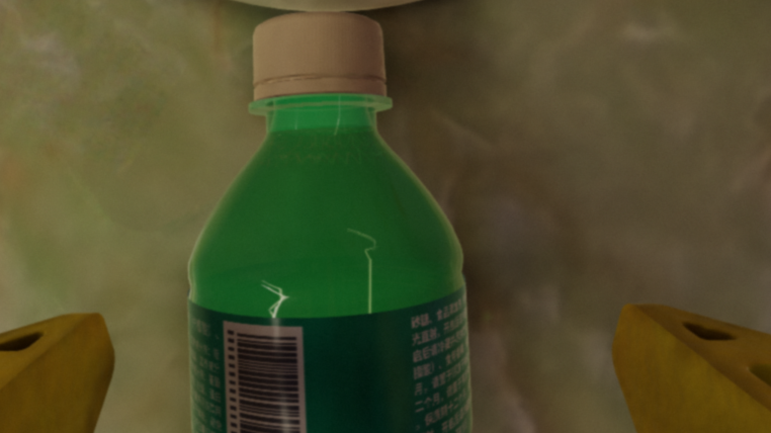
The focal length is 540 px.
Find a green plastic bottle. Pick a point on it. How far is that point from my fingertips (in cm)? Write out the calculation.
Where the fingertips would meet: pixel (362, 339), depth ≈ 9.4 cm
Green plastic bottle: pixel (310, 239), depth ≈ 9.6 cm
Ahead = object depth - fingertip depth = 9.6 - 9.4 = 0.2 cm
Right of the fingertips ≈ -0.9 cm
Down from the fingertips ≈ -1.7 cm
Total distance = √(ahead² + right² + down²) = √(0.2² + (-0.9)² + (-1.7)²) = 1.9 cm
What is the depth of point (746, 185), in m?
0.159
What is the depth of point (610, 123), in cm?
15.8
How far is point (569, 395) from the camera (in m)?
0.155
